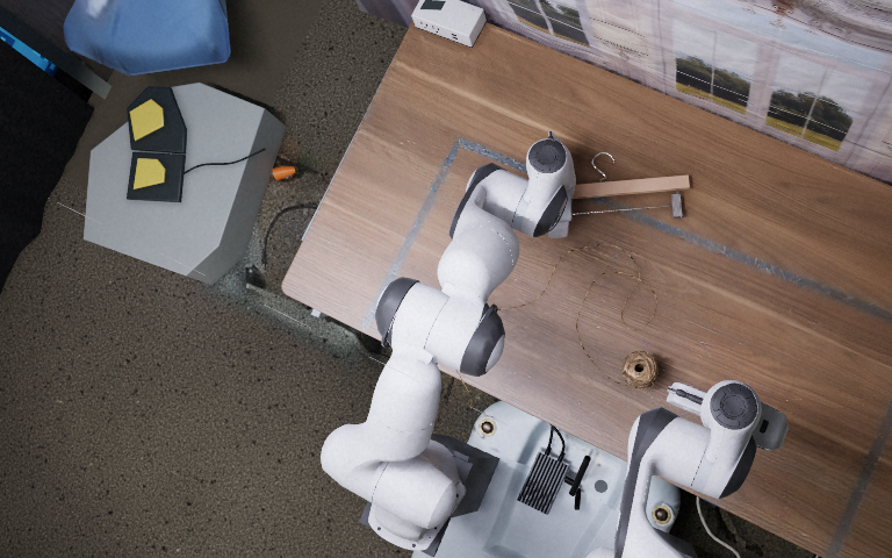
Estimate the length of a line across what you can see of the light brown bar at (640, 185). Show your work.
Real span ~ 20.3 cm
Endpoints: (590, 183), (689, 187)
Apparent span = sqrt((689 - 590)**2 + (187 - 183)**2) = 99 px
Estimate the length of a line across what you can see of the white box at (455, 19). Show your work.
Real span ~ 15.1 cm
Endpoints: (417, 5), (481, 29)
Apparent span = sqrt((481 - 417)**2 + (29 - 5)**2) = 68 px
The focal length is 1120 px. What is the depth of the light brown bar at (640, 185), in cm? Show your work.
Depth = focal length * real span / apparent span = 1120 * 20.3 / 99 = 229.7 cm
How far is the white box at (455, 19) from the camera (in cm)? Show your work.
Depth = focal length * real span / apparent span = 1120 * 15.1 / 68 = 248.7 cm
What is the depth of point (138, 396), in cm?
337.4
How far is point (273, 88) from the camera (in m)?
3.459
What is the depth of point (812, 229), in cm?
226.6
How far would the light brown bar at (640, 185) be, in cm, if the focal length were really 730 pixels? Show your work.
Depth = focal length * real span / apparent span = 730 * 20.3 / 99 = 149.7 cm
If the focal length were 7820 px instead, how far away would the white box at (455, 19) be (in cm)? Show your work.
Depth = focal length * real span / apparent span = 7820 * 15.1 / 68 = 1736.5 cm
